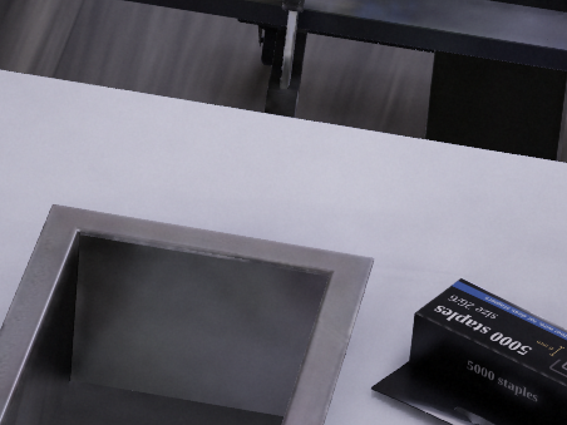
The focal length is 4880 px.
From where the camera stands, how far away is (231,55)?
4.250 m

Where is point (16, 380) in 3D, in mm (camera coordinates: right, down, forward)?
(-127, 80, 2327)

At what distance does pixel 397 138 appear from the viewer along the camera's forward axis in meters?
2.535

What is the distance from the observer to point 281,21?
2.878 meters

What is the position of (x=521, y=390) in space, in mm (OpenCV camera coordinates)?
(113, 85, 2325)

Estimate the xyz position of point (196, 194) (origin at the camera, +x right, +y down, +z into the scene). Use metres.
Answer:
(-0.044, -0.009, 2.475)

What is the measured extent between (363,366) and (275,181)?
16.5 centimetres

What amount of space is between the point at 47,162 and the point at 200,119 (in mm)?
92

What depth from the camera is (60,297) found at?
2412mm

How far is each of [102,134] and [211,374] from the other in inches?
5.58

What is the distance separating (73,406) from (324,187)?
19.8 centimetres

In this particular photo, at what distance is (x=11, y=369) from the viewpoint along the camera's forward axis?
2.334 m

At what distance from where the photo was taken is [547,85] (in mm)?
2958

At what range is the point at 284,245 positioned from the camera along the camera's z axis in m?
2.442

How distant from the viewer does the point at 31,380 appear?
2365 mm

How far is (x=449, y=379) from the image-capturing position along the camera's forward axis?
2351 millimetres
